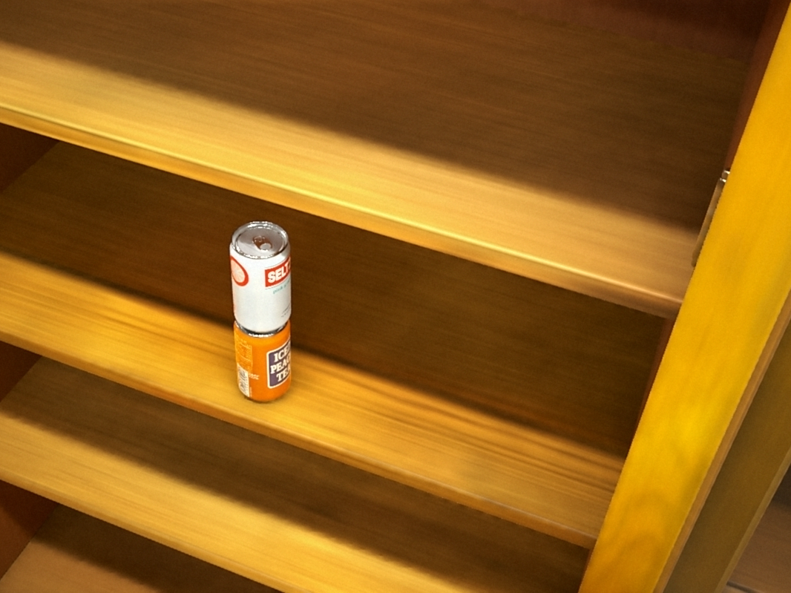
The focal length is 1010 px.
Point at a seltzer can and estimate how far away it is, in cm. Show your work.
Position in the image: (259, 280)
Edges: (259, 221), (261, 333)
Apparent size = sqrt((261 - 259)^2 + (333 - 221)^2) = 112 px
Real size: about 11.3 cm
Depth = focal length * real size / apparent size = 1010 * 11.3 / 112 = 101.9 cm
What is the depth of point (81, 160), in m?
1.397
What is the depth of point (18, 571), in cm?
164.6
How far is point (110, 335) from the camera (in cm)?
115.5
